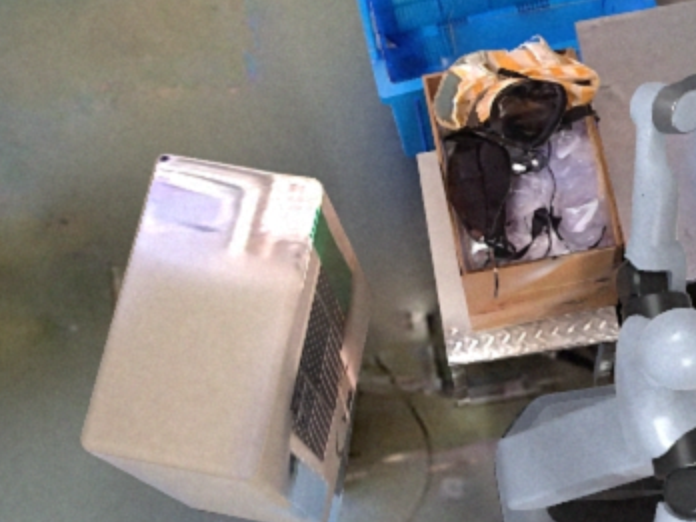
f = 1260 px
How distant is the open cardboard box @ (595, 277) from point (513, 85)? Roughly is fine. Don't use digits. fifty centimetres
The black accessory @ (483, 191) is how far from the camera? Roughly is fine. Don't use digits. two hundred eighty-nine centimetres
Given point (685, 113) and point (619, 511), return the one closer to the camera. point (685, 113)
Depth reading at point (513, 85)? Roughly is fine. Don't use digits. two hundred eighty-six centimetres
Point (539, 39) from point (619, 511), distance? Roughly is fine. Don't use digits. one hundred twenty-one centimetres
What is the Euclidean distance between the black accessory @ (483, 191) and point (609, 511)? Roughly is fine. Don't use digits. ninety-four centimetres
